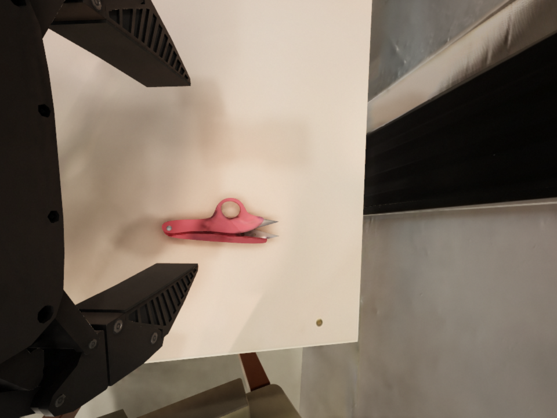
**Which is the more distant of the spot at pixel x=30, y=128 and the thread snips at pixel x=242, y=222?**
The thread snips at pixel x=242, y=222

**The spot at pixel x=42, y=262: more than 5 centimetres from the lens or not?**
Yes

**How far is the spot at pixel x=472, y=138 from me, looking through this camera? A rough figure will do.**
42 centimetres

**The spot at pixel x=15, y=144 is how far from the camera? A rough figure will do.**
6 centimetres

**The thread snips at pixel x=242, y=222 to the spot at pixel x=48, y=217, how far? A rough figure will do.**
22 centimetres

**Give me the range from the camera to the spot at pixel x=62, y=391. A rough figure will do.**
9 centimetres

